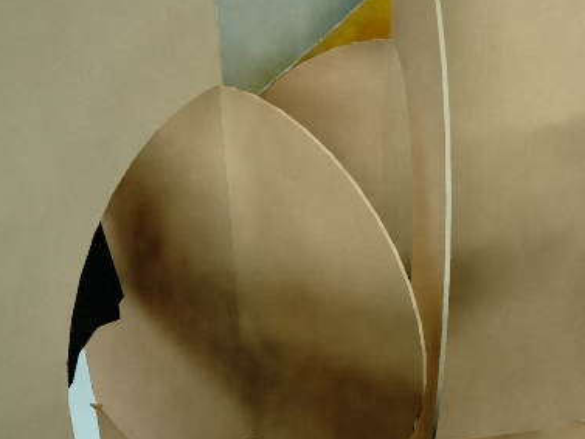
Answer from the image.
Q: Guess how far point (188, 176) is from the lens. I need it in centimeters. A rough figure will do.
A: Point (188, 176) sits about 6 cm away.
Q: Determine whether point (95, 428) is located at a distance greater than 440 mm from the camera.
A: No
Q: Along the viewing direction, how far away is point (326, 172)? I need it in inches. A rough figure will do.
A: 2 in, roughly.
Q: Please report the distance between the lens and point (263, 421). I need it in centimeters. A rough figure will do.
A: Approximately 7 cm.
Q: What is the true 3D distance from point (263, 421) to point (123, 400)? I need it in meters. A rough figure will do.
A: The distance is about 0.04 m.
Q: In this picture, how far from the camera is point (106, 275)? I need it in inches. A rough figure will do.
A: Looks like 3 in.
